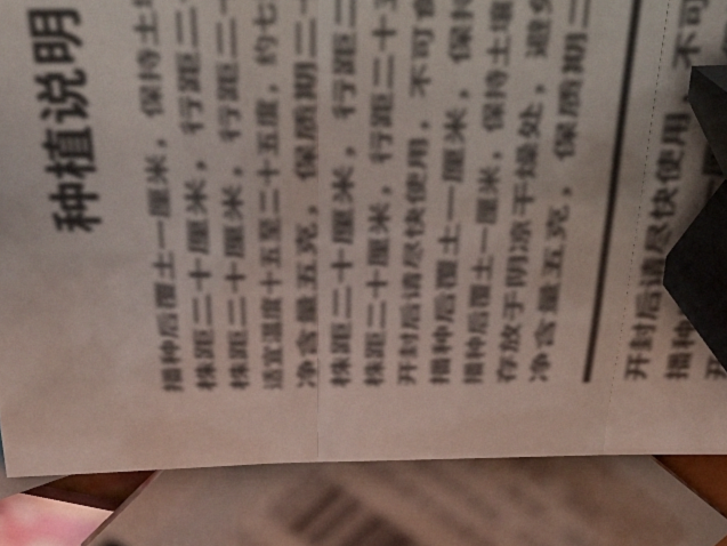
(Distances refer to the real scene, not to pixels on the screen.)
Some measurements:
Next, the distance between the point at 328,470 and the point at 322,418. roughly 0.011 meters
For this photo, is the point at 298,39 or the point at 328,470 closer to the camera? the point at 298,39
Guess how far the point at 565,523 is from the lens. roughly 0.126 meters
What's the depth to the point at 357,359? roughly 0.108 meters
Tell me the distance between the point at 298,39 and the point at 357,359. roughly 0.034 meters
